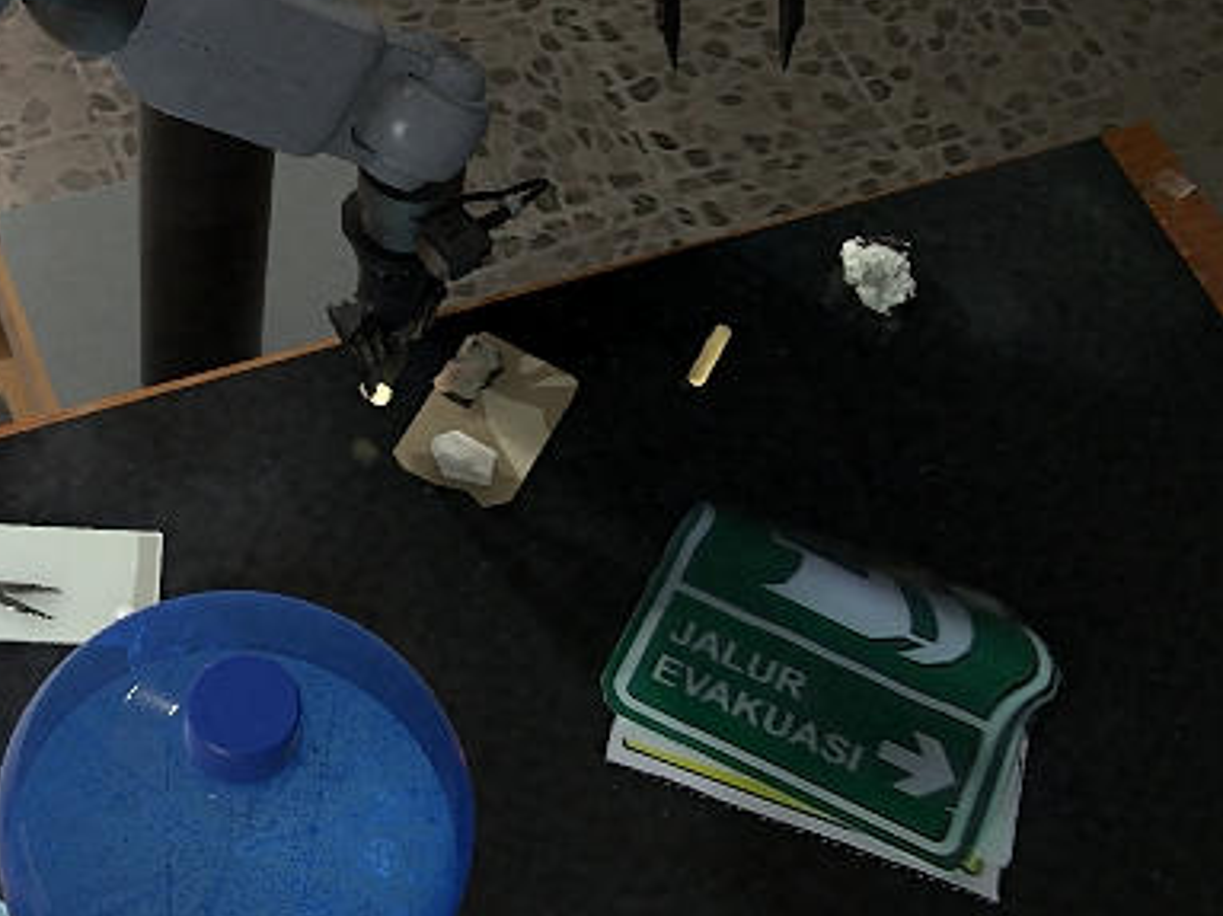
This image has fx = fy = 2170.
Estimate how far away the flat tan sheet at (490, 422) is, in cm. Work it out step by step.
Actual size ≈ 10.0 cm
Endpoints: (434, 389), (539, 452)
Apparent size = √((539 − 434)² + (452 − 389)²) = 122 px
Distance from the camera = focal length × actual size / apparent size = 2170 × 10.0 / 122 = 177.9 cm
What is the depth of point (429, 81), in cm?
141.5
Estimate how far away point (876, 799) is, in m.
1.601
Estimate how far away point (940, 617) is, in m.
1.658
